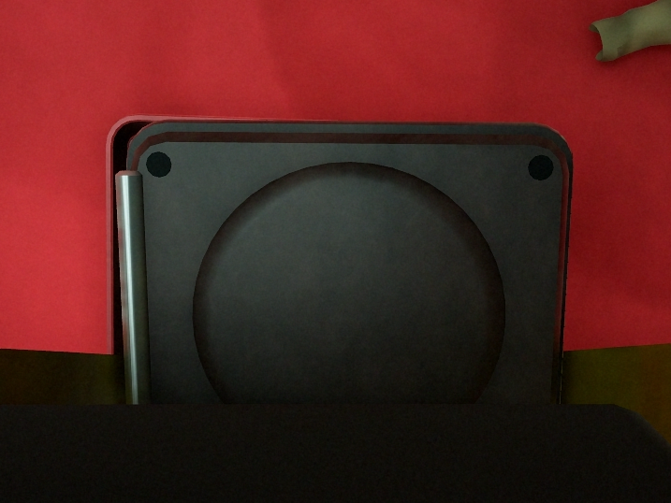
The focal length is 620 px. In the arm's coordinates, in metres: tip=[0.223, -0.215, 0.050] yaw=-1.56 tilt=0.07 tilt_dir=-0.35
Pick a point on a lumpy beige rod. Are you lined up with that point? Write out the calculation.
Lumpy beige rod: at (656, 18)
Spot straight below the gripper: (347, 341)
Gap right in the image ≈ 0.066 m
Gap up in the image ≈ 0.071 m
Image right, in the arm's axes = (cos(yaw), sin(yaw)) = (cos(-1.56), sin(-1.56)) = (0.011, -1.000)
Image up, in the arm's axes = (-sin(yaw), cos(yaw)) = (1.000, 0.011)
Move = gap right × image right + gap up × image up = 0.066 × (0.011, -1.000) + 0.071 × (1.000, 0.011) = (0.072, -0.065) m
New position = tip + move = (0.223, -0.215) + (0.072, -0.065) = (0.295, -0.280) m
Distance to move = √(0.072² + (-0.065)²) = 0.097 m
Lined up (within 0.02 m)? 0.097 ≥ 0.02, so no
